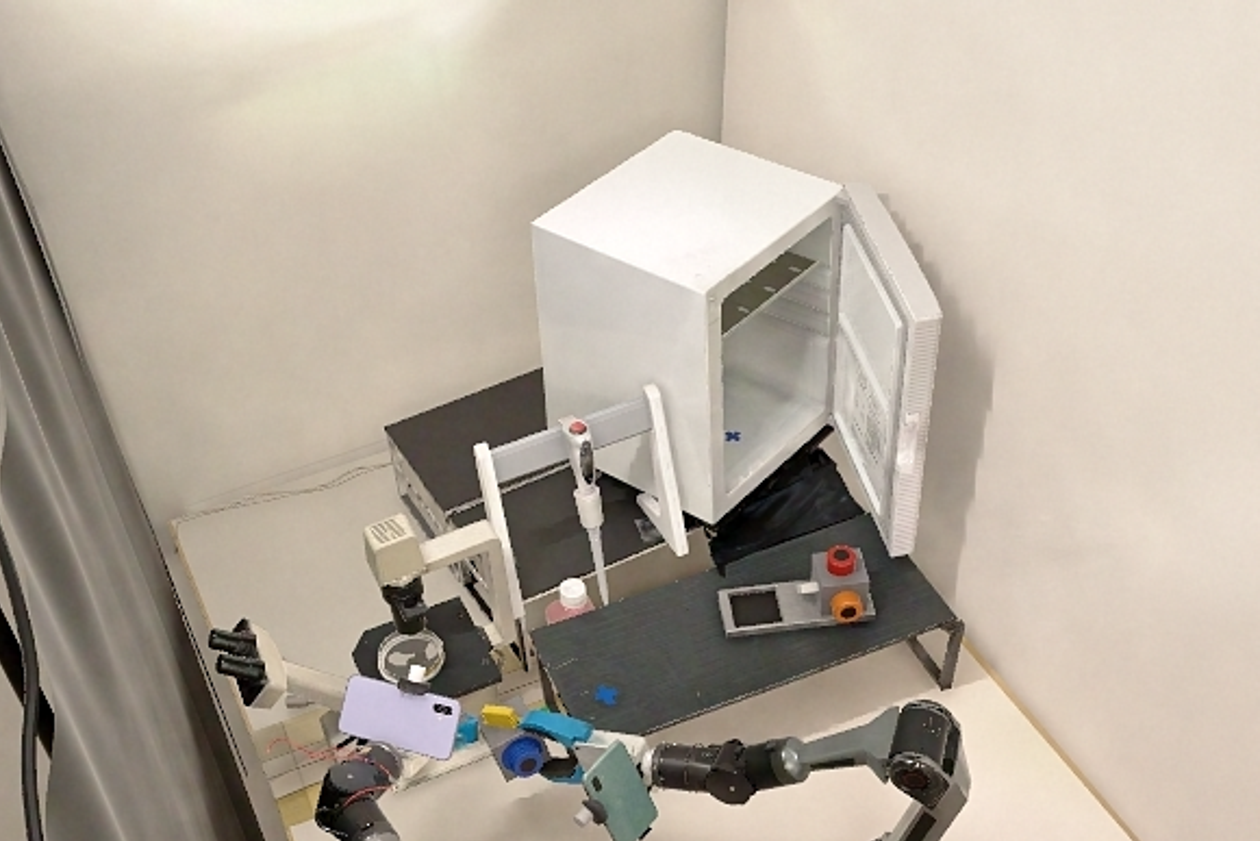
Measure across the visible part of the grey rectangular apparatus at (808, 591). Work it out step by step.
Actual span ~ 22.0 cm
Edge pixels: (721, 609), (868, 580)
Apparent span = sqrt((868 - 721)**2 + (609 - 580)**2) = 150 px
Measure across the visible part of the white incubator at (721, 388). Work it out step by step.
Actual span ~ 56.7 cm
Edge pixels: (703, 527), (753, 154)
Apparent span = sqrt((753 - 703)**2 + (527 - 154)**2) = 376 px
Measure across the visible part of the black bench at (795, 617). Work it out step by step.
Actual span ~ 61.1 cm
Edge pixels: (536, 658), (944, 595)
Apparent span = sqrt((944 - 536)**2 + (658 - 595)**2) = 413 px
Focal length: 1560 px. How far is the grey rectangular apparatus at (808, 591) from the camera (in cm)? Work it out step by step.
Depth = focal length * actual span / apparent span = 1560 * 22.0 / 150 = 228.8 cm
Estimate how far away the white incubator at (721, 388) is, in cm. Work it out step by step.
Depth = focal length * actual span / apparent span = 1560 * 56.7 / 376 = 235.2 cm
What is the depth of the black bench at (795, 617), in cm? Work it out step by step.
Depth = focal length * actual span / apparent span = 1560 * 61.1 / 413 = 230.8 cm
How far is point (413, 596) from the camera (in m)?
2.15
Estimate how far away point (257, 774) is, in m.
3.32
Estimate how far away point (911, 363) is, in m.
2.06
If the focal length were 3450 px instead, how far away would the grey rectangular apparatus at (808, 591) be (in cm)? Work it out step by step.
Depth = focal length * actual span / apparent span = 3450 * 22.0 / 150 = 506.0 cm
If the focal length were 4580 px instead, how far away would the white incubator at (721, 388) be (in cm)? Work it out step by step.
Depth = focal length * actual span / apparent span = 4580 * 56.7 / 376 = 690.7 cm
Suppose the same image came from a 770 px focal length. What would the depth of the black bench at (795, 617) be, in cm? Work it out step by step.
Depth = focal length * actual span / apparent span = 770 * 61.1 / 413 = 113.9 cm
